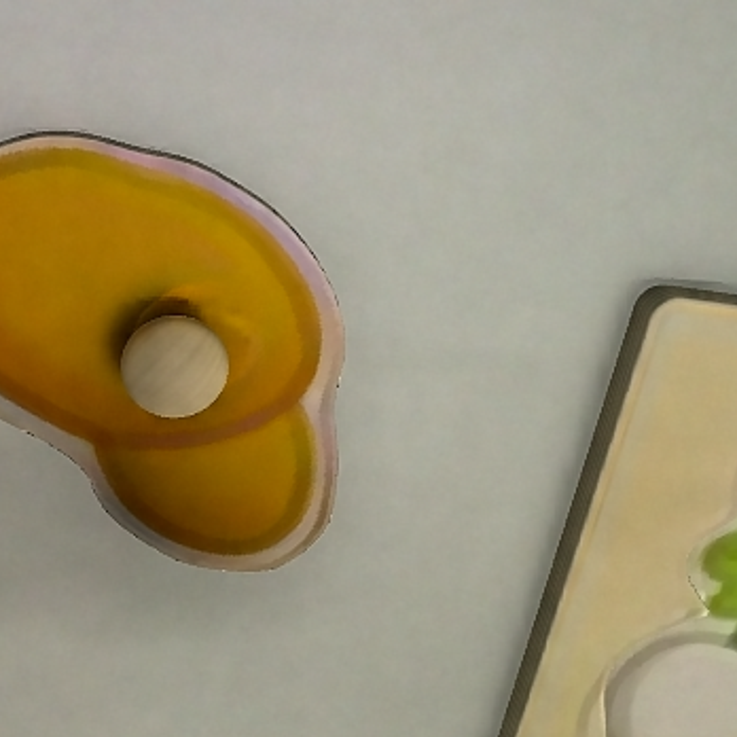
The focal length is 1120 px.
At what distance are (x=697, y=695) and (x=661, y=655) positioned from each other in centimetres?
1.1

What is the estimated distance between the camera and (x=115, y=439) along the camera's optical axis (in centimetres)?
14.4

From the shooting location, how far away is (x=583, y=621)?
16.7 cm

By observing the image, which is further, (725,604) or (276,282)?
(725,604)

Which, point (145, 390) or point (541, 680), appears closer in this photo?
point (145, 390)

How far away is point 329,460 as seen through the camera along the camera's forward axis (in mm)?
151

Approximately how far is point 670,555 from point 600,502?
15 millimetres

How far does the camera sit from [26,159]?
12.6cm

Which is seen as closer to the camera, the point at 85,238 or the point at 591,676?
the point at 85,238

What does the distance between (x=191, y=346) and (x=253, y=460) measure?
2.4cm

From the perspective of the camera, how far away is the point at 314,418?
0.148 m

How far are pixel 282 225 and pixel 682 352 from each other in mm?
56

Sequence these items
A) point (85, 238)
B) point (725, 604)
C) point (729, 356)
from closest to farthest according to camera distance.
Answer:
point (85, 238) → point (729, 356) → point (725, 604)

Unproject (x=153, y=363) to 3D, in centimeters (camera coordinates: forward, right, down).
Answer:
(13.1, -2.6, -0.1)

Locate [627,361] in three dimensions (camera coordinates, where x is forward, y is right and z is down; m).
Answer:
(0.153, 0.034, -0.001)

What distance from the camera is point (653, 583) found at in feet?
0.546

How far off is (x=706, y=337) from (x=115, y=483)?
0.080m

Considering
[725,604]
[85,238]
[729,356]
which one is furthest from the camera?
[725,604]

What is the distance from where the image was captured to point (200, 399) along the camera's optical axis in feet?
0.441

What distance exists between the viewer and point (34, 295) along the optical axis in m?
0.133

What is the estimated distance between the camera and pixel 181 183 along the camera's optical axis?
0.131 m

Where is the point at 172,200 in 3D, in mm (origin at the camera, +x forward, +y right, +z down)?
(132, -24, -20)

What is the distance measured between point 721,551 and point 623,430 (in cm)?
2.9
